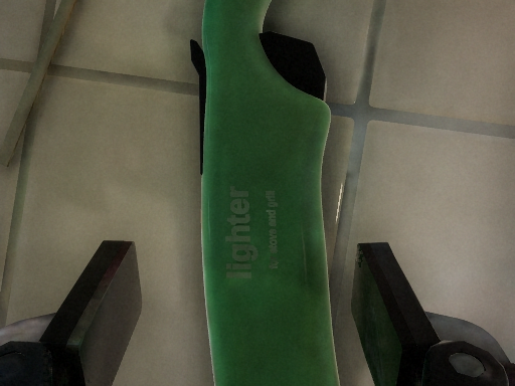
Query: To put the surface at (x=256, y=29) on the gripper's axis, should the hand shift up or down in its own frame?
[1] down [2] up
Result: [2] up
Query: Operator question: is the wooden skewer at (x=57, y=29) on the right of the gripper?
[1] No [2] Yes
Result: [1] No
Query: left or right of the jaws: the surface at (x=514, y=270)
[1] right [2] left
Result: [1] right
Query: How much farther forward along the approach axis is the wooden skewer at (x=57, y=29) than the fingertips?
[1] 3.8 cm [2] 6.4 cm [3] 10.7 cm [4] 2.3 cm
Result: [2] 6.4 cm
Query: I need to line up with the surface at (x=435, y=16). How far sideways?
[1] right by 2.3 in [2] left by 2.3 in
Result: [1] right by 2.3 in
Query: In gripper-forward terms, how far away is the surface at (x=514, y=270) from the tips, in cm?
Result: 1.2 cm.
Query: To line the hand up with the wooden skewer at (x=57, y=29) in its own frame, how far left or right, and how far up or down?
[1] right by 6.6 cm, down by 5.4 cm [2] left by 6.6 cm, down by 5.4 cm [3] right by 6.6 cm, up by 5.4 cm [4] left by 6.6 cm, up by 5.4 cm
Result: [4] left by 6.6 cm, up by 5.4 cm
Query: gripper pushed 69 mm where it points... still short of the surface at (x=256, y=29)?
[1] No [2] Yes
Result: [1] No
